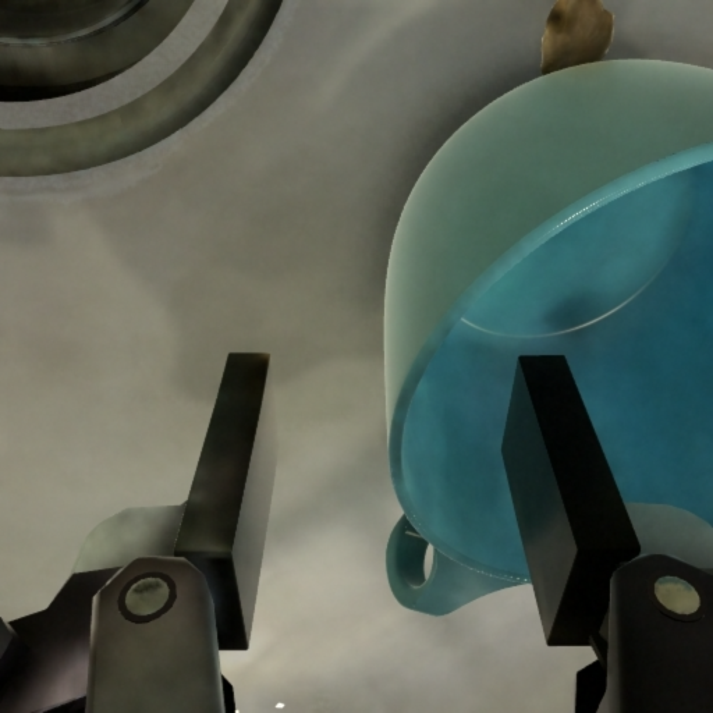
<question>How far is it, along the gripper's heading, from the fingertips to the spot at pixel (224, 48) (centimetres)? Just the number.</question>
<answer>5.2</answer>
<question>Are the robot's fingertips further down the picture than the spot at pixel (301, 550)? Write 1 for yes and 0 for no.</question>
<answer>0</answer>
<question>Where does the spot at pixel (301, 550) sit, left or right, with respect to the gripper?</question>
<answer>left</answer>
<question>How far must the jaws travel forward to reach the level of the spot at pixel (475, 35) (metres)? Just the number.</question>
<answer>0.058</answer>
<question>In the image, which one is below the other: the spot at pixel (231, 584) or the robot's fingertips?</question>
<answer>the spot at pixel (231, 584)</answer>
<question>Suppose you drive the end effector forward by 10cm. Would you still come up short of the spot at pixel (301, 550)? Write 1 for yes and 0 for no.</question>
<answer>0</answer>
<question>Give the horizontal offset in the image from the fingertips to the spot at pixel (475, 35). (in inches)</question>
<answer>0.7 right</answer>
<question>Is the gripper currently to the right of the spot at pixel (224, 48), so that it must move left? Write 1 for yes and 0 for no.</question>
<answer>1</answer>
